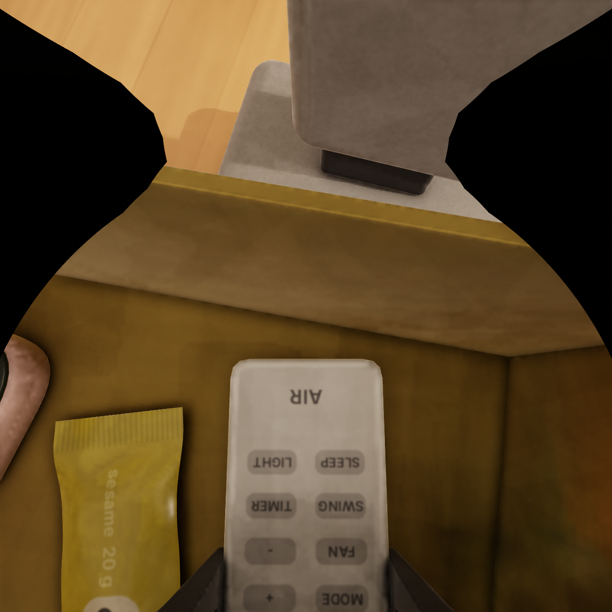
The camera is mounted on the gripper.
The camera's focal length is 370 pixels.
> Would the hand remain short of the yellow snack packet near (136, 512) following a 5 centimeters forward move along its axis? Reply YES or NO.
NO
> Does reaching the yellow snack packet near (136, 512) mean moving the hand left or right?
I'm going with left.
